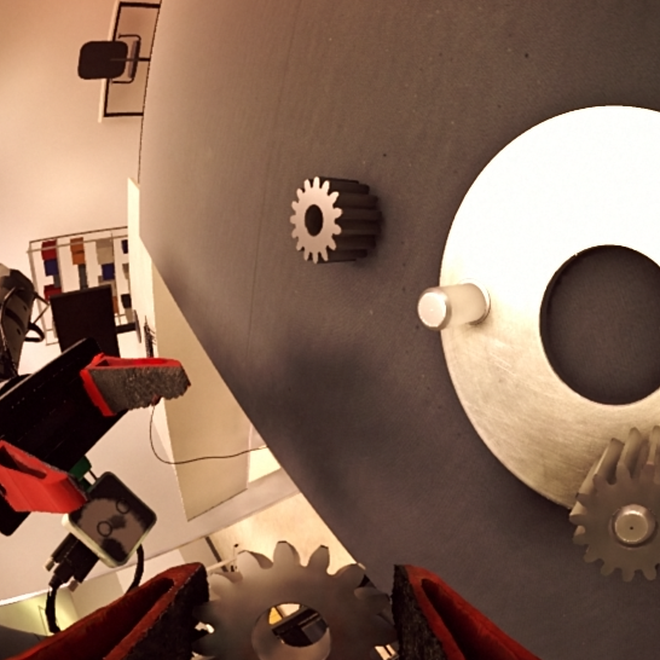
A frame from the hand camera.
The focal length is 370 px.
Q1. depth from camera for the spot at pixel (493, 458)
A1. 14.0 cm

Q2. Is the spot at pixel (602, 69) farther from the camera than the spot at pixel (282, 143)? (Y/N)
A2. N

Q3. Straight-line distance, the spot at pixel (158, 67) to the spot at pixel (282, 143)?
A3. 48.3 cm

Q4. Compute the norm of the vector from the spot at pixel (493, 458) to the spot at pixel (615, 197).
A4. 11.3 cm

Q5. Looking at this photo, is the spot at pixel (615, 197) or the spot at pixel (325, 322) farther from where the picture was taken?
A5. the spot at pixel (325, 322)

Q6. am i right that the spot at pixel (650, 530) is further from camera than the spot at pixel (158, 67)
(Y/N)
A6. N

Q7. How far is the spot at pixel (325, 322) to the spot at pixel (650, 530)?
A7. 19.2 cm

